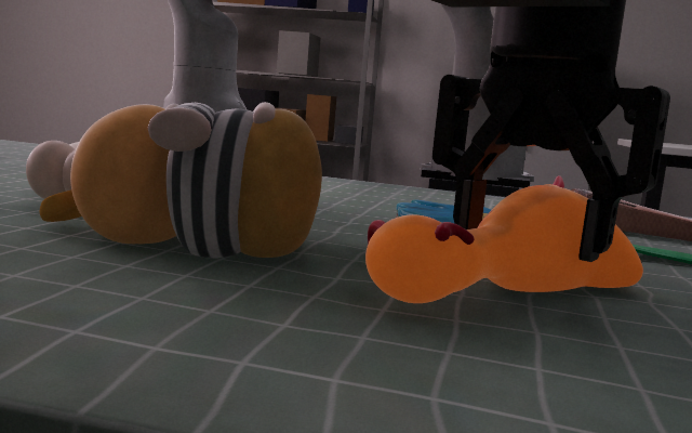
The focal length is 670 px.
Q1. Can u tell how long the plush toy located at (262, 168) is
[a] 15.9 centimeters
[b] 72.0 centimeters
[c] 33.8 centimeters
A1. a

Q2. What's the depth to the plush toy located at (262, 168)?
[a] 40.5 centimeters
[b] 191.5 centimeters
[c] 416.5 centimeters
[d] 88.0 centimeters
A2. a

Q3. Compute the depth of the orange rubber chicken in camera coordinates.
[a] 67.8 centimeters
[b] 32.9 centimeters
A3. b

